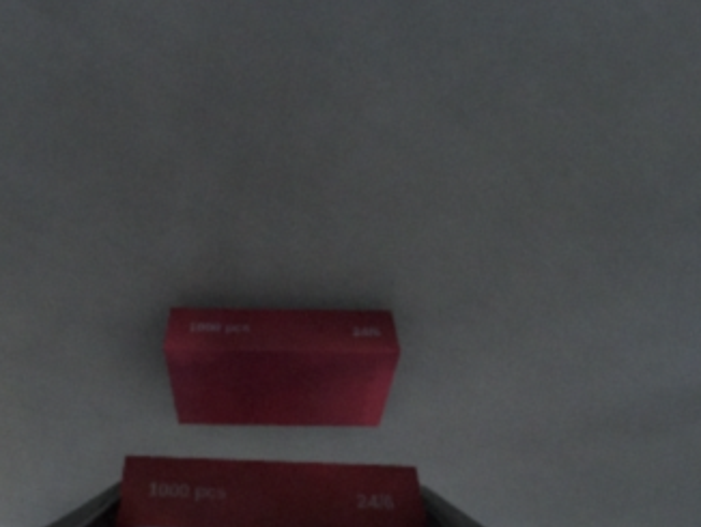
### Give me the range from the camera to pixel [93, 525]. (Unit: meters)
Around 0.093 m.

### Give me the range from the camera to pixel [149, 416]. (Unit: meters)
Around 0.192 m.

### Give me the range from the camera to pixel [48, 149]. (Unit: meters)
Around 0.121 m.

